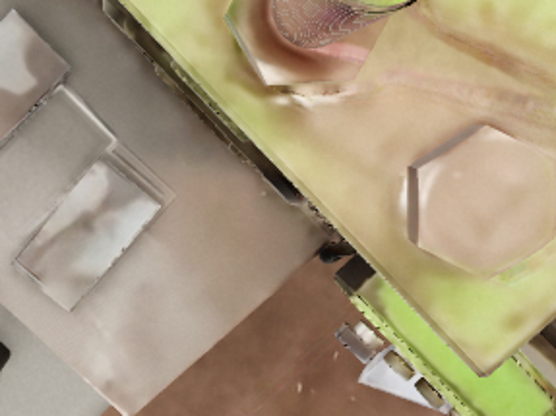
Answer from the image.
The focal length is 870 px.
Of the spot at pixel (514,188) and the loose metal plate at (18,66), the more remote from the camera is the loose metal plate at (18,66).
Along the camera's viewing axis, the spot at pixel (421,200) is 23.0 cm out.
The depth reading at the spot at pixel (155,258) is 69.6 cm.
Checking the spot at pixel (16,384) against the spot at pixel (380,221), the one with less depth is the spot at pixel (380,221).
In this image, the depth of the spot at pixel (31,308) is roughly 69.0 cm.
